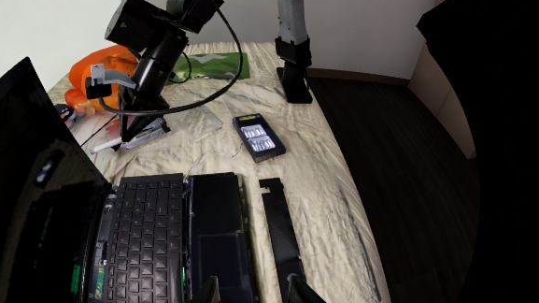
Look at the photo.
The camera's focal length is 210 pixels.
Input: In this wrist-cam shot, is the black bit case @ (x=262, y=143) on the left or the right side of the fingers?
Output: Right
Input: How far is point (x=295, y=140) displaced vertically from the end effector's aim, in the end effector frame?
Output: Up: 8 millimeters
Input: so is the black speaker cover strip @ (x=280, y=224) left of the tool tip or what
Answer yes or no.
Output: No
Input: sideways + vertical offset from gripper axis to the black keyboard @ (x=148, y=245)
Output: Left: 138 millimeters, down: 105 millimeters
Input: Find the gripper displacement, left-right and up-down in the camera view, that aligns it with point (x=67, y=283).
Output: Left: 236 millimeters, down: 131 millimeters
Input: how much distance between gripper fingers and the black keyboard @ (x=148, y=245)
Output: 230 millimeters
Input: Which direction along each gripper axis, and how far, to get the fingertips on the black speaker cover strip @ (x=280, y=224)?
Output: Right: 50 millimeters, down: 93 millimeters, forward: 202 millimeters
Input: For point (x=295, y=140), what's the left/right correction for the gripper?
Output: Right: 103 millimeters
